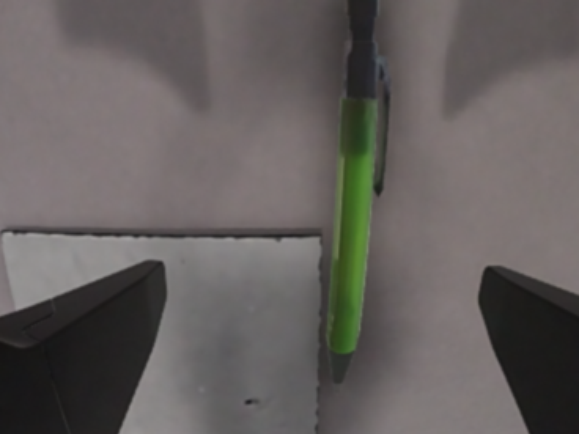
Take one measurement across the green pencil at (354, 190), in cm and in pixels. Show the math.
True span ≈ 1.5 cm
Edges: (336, 190), (380, 192)
Span in pixels = √((380 - 336)² + (192 - 190)²) = 44 px
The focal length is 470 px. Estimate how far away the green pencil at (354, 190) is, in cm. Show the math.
Distance = focal length × true span / span in pixels = 470 × 1.5 / 44 = 16.0 cm
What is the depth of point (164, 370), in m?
0.179
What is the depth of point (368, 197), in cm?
15.2
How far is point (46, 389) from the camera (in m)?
0.057
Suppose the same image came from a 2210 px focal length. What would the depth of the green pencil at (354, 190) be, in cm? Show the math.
Distance = focal length × true span / span in pixels = 2210 × 1.5 / 44 = 75.3 cm
